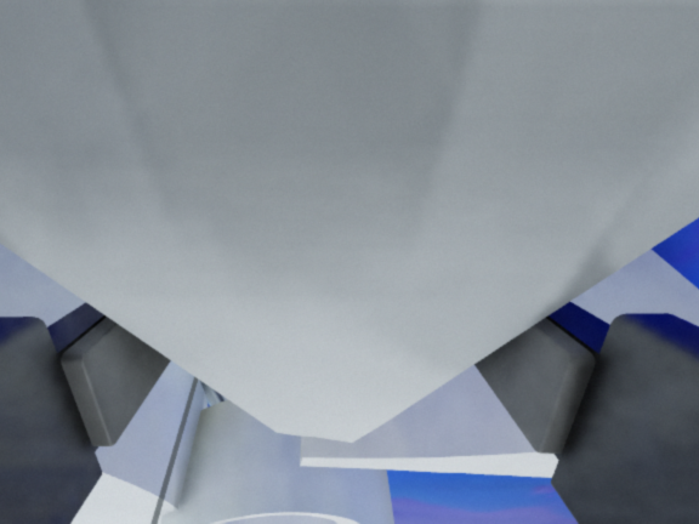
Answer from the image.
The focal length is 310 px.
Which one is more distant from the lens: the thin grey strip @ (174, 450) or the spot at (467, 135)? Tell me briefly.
The thin grey strip @ (174, 450) is the farther one.
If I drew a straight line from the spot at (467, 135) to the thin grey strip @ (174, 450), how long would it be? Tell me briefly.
Close to 32.4 cm.
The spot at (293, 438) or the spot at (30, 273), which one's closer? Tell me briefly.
The spot at (30, 273) is in front.
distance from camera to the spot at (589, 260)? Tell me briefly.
It's roughly 4.1 cm from the lens.
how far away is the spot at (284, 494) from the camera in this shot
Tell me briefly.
Depth: 26.8 cm.
